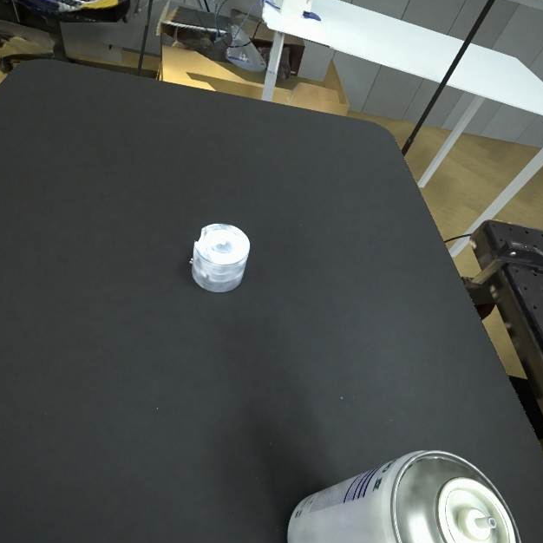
How far does the spot at pixel (382,203) sit from the translucent lid at (218,242) (millimeters)?
Answer: About 314 mm.
How far back from the lens is the spot at pixel (67,331) (millimeters)?
Answer: About 332 mm.
Camera-to-translucent lid at (218,242) range (millimeters)?
Answer: About 373 mm.
